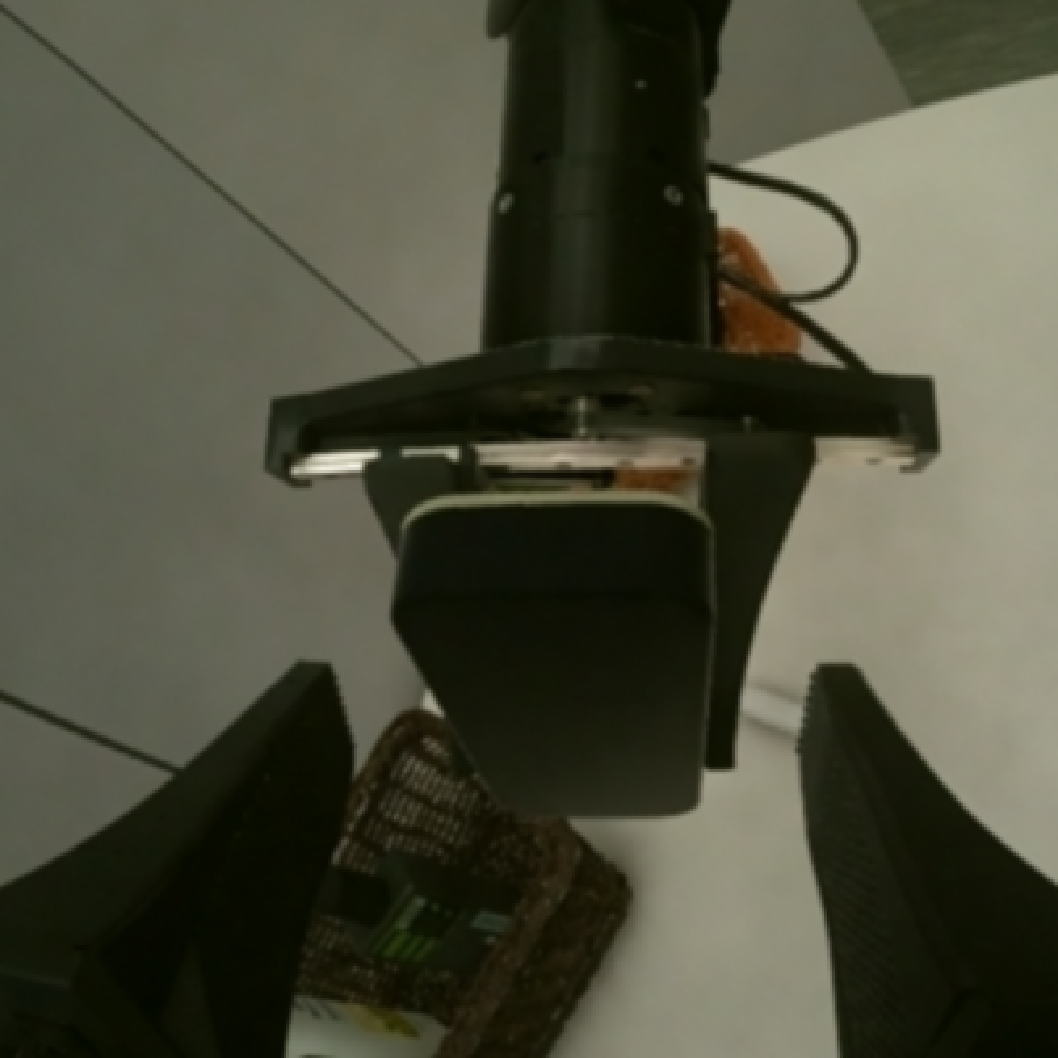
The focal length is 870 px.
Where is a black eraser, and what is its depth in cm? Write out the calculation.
Pixel: (500, 639)
Edges: (409, 655), (710, 655)
Size in the image = 710 - 409 = 301 px
Actual size ≈ 4.9 cm
Distance from the camera = focal length × actual size / size in the image = 870 × 4.9 / 301 = 14.2 cm
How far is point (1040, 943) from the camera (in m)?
0.07
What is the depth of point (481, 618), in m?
0.13
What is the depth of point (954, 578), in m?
0.48
